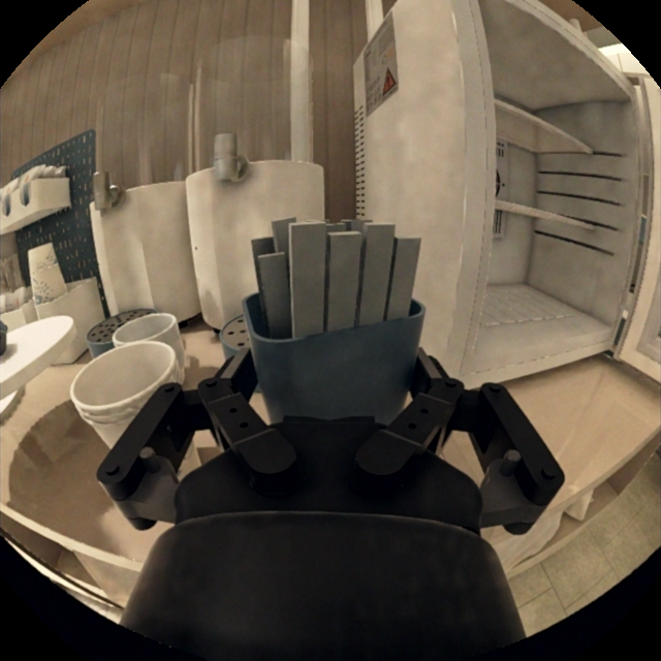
1. Can you tell if the mini fridge shelf seen at (513, 126) is more than 110 mm away from the camera?
Yes
2. How far is it from the surface at (338, 247) over to the flat stick seen at (373, 310)?
30 mm
3. Is the flat stick seen at (373, 310) nearer the camera than the surface at (472, 70), or is it the reverse?
The flat stick seen at (373, 310)
4. For my depth test, please say which of the surface at (82, 191) and the surface at (296, 353) is the farther object.
The surface at (82, 191)
5. How far from the camera would you say the surface at (370, 390) is?
125 mm
6. For this image, determine the depth of the surface at (338, 247).
87 mm
